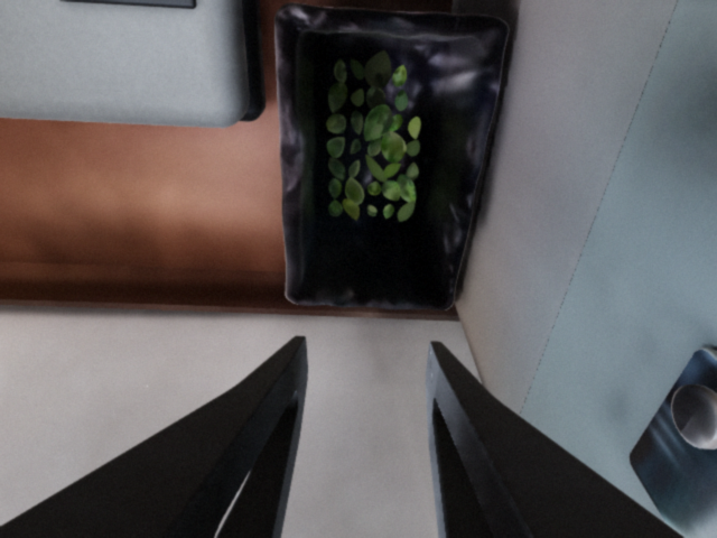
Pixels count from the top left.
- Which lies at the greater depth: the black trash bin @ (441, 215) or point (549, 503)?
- the black trash bin @ (441, 215)
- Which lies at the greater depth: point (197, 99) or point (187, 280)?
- point (187, 280)
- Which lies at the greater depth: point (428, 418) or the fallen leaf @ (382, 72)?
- the fallen leaf @ (382, 72)
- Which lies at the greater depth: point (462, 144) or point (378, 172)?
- point (378, 172)
